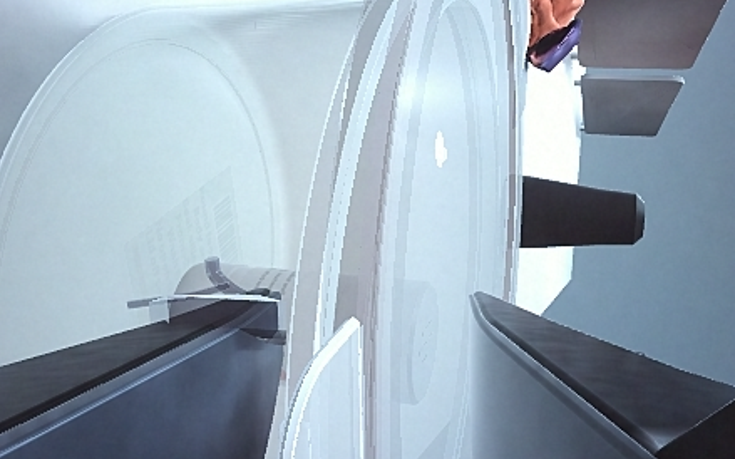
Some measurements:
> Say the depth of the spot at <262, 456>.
88 millimetres
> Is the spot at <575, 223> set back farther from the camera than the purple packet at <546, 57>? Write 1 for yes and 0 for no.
0
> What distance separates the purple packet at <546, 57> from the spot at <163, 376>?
1002 millimetres
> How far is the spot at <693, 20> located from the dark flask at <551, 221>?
1171 millimetres
